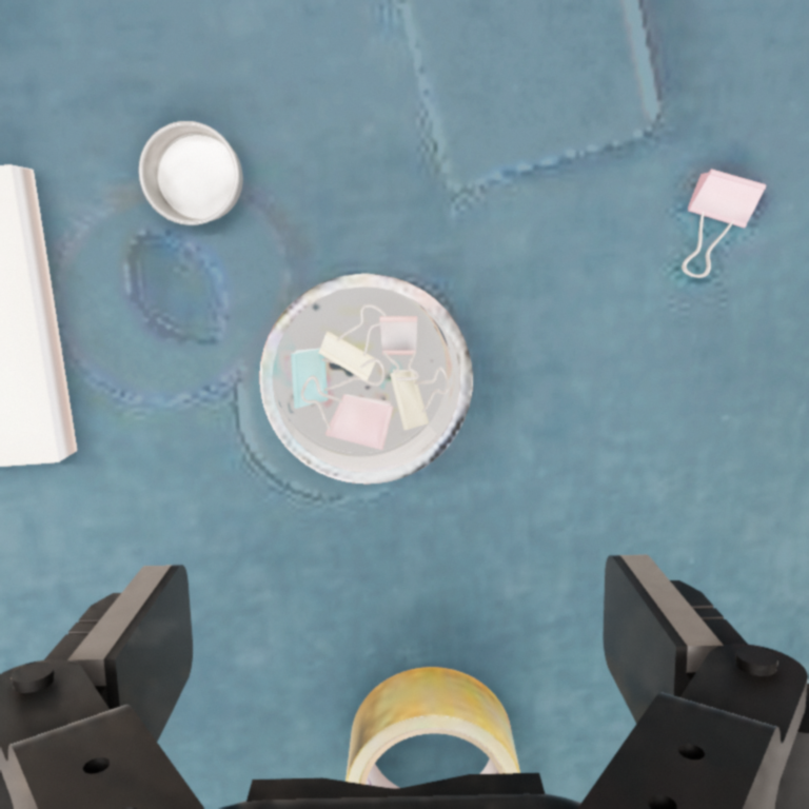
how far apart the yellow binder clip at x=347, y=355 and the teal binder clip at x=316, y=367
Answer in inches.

0.7 in

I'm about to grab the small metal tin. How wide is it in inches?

I'd put it at 2.0 in.

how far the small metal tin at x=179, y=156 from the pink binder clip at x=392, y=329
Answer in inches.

Roughly 5.7 in in a straight line.

